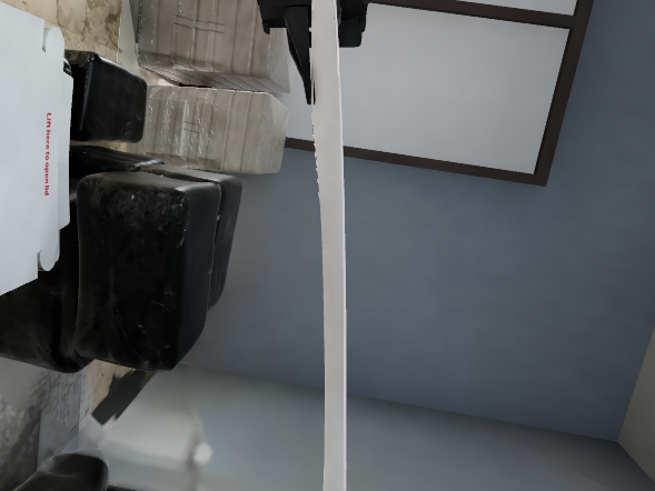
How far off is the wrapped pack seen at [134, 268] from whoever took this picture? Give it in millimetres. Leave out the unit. 829
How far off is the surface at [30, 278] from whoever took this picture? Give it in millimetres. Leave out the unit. 636
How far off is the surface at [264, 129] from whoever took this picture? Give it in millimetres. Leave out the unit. 1921
